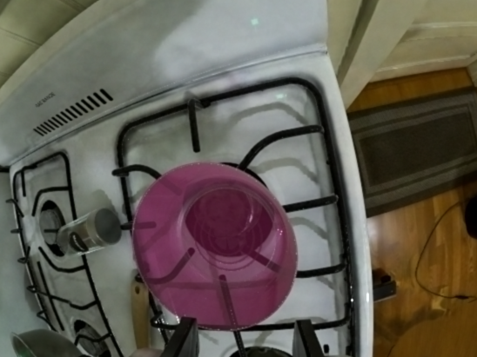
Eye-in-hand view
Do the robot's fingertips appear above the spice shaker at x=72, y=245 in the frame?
No.
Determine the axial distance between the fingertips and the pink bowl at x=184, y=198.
3.9 inches.
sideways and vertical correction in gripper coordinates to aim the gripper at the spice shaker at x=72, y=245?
Left 8.1 inches, down 0.4 inches.
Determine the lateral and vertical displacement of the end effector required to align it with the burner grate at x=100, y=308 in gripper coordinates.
Left 8.6 inches, down 5.0 inches.
